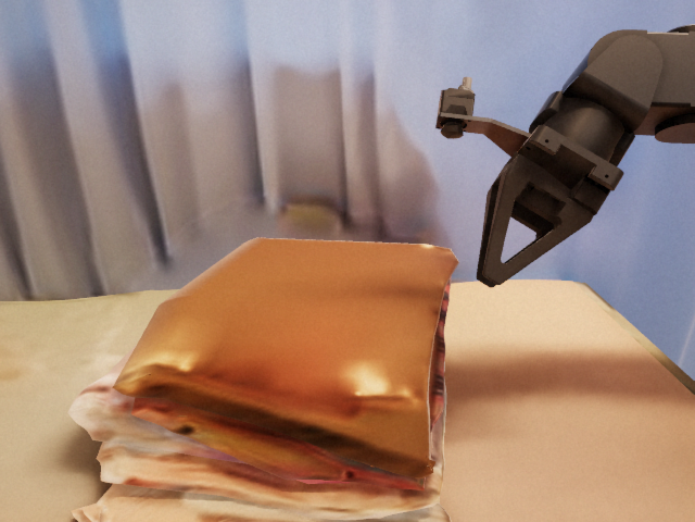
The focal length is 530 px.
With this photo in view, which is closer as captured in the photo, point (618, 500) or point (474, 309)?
point (618, 500)

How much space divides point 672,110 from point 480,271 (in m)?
0.179

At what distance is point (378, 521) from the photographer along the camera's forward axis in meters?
0.372

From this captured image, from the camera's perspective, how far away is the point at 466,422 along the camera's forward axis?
495mm

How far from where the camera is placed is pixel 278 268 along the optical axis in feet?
1.722

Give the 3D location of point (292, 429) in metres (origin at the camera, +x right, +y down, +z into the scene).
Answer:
(-0.038, 0.117, 0.373)

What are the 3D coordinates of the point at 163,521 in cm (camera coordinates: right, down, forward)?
(-12.6, 17.8, 36.4)

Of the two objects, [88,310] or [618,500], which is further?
[88,310]

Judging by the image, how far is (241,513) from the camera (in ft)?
1.227

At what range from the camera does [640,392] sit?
0.536 metres

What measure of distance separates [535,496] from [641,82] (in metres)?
0.315

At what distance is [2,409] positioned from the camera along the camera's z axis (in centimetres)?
50.7

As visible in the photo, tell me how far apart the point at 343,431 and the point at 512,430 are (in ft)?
0.640

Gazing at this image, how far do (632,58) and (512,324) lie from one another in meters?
0.357

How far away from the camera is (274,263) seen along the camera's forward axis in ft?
1.748

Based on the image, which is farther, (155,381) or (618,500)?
(618,500)

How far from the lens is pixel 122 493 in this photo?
0.395 metres
